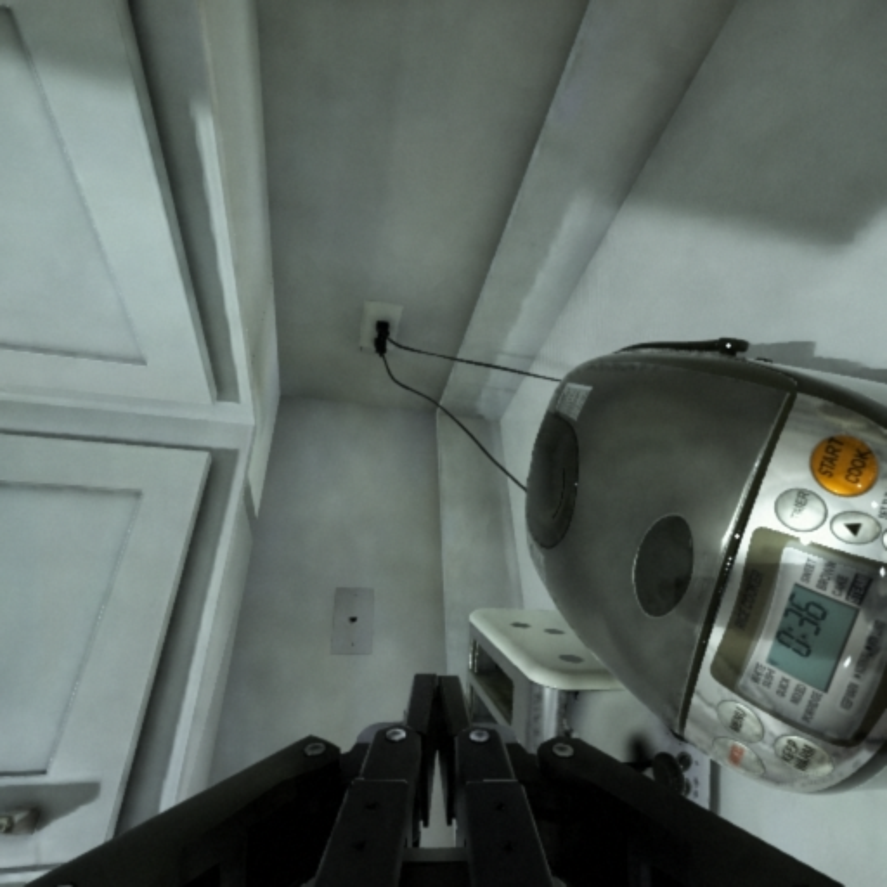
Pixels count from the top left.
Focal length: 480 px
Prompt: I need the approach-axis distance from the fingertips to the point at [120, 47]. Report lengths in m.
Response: 0.118 metres.

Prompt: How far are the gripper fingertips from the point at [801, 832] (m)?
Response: 0.414 metres.

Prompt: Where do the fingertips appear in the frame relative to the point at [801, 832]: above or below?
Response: Above.

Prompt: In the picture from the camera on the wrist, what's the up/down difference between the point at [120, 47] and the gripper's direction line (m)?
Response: Up 0.337 metres.

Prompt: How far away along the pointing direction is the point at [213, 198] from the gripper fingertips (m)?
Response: 0.219 metres.

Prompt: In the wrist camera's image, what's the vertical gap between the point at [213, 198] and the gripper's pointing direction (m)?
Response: Up 0.301 metres.

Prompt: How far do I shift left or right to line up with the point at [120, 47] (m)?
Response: Left 0.196 metres.

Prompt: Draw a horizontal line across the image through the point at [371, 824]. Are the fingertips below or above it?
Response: Above.

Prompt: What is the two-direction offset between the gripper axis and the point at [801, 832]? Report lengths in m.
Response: Right 0.280 metres and down 0.203 metres.

